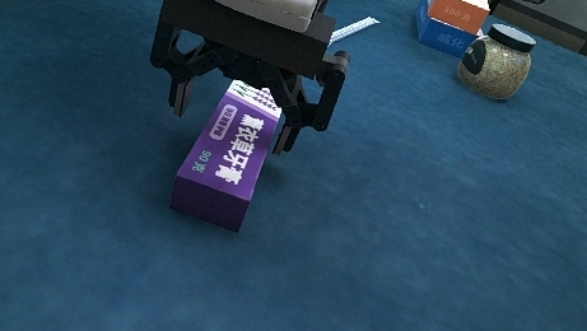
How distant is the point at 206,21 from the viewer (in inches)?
10.67

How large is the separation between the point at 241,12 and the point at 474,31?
724 mm

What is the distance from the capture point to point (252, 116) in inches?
17.59

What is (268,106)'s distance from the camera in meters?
0.47

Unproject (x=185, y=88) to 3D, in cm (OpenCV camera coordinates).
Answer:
(-8.6, -6.1, 39.7)

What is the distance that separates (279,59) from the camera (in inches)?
10.95

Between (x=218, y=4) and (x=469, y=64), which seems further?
(x=469, y=64)

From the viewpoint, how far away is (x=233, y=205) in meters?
0.35

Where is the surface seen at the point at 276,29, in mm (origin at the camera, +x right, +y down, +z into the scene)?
(-9, -70, 266)

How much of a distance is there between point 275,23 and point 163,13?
0.07m

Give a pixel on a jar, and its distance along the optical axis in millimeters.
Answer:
[489, 71], 763 millimeters

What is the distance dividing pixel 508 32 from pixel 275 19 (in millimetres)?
620

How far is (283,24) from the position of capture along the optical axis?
0.832 feet

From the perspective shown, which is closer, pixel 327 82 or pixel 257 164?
pixel 327 82

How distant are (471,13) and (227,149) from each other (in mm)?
636

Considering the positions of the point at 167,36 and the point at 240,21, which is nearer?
the point at 240,21

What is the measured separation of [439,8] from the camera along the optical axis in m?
0.88

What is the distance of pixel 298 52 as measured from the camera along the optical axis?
0.27 m

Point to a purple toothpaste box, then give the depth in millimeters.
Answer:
(213,191), 351 millimeters

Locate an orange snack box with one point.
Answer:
[473,8]
